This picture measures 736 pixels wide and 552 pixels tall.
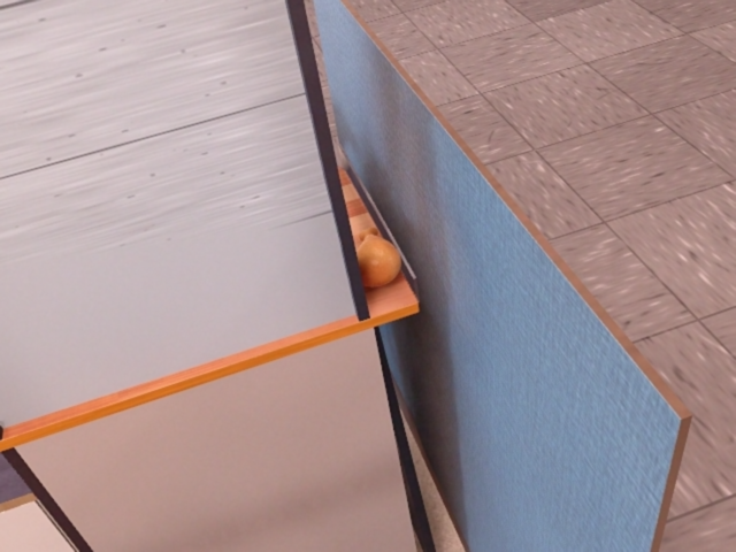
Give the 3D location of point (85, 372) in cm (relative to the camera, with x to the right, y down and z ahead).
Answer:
(-23.9, 8.1, 64.1)

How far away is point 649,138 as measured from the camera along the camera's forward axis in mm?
1727

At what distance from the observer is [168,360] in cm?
66.1

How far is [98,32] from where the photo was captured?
476mm

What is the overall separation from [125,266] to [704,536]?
0.856 meters

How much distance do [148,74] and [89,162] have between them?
78 mm

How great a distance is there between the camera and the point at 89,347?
62.6 centimetres

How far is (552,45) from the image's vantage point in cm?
212.5

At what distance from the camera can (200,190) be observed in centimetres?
56.7

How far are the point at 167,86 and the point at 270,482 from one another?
17.54 inches

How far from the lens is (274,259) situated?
628mm

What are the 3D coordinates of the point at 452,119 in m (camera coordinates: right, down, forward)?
(0.213, -0.396, 1.908)

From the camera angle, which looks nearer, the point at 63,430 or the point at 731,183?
the point at 63,430

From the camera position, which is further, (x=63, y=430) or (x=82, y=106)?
(x=63, y=430)

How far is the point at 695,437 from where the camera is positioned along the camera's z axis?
44.78 inches

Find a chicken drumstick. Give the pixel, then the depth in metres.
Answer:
[375, 252], 0.697 metres

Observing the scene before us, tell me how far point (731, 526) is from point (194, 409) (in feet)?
2.514

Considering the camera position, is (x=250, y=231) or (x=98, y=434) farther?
(x=98, y=434)
